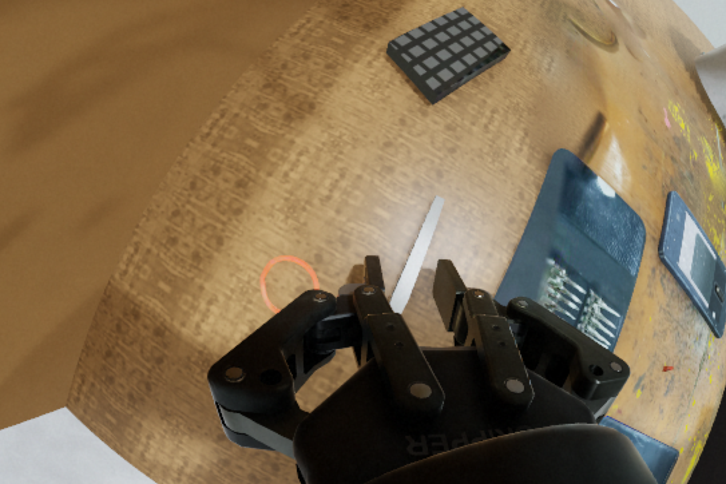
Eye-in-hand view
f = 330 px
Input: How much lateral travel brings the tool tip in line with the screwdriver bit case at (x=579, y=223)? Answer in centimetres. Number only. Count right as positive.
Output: 12.7
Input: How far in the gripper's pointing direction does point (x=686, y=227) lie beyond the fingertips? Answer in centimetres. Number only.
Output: 3.9
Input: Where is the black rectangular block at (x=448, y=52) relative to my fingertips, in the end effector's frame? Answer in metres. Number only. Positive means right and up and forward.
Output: 0.038, 0.130, 0.077
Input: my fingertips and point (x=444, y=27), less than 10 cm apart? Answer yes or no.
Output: no
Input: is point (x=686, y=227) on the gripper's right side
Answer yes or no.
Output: yes
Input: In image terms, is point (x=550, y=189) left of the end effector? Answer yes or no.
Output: no
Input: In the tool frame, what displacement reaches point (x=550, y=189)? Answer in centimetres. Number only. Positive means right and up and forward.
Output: 10.4, 4.2, 3.9
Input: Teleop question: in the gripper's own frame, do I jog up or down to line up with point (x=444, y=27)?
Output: up
